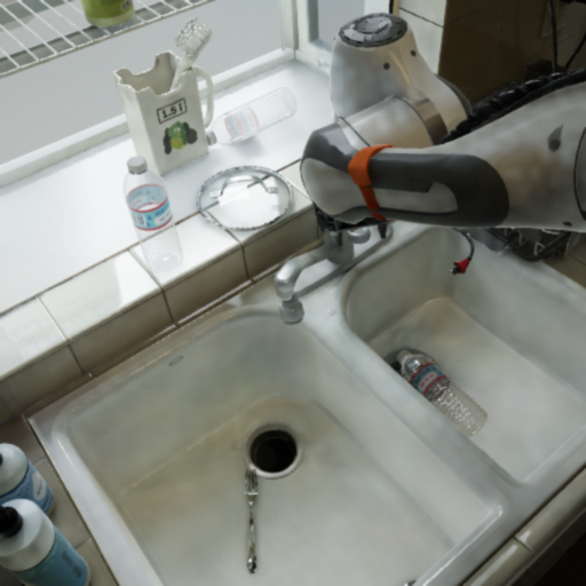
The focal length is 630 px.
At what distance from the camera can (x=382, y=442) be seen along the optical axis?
104.3 centimetres

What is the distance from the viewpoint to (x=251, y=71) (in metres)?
1.376

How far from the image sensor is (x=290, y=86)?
53.40 inches

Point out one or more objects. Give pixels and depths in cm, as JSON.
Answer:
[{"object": "clear plastic water bottle", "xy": [152, 204], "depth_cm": 90.4}, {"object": "white dish brush", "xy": [193, 45], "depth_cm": 104.6}, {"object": "white pitcher", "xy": [169, 135], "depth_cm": 112.6}, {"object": "glass pot lid", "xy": [242, 205], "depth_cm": 107.9}, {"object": "faucet spout", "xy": [288, 279], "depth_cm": 84.4}]

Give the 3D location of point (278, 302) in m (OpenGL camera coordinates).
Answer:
(-0.024, -0.017, -1.071)

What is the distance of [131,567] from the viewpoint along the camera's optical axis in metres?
0.791

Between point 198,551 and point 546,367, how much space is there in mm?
702

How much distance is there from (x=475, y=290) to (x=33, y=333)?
800 mm

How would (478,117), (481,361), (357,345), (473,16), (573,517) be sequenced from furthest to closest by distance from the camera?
(481,361), (473,16), (357,345), (573,517), (478,117)

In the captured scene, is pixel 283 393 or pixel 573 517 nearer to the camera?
pixel 573 517

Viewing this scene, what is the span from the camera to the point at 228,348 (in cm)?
109.3

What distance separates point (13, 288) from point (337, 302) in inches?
20.57

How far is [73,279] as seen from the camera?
1.011m

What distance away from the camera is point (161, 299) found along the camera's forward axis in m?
1.003

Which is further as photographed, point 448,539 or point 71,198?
point 71,198

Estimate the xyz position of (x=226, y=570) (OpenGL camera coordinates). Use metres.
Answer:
(-0.108, -0.450, -1.022)

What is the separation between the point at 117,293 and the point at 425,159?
0.629m

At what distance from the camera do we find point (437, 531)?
103.5 centimetres
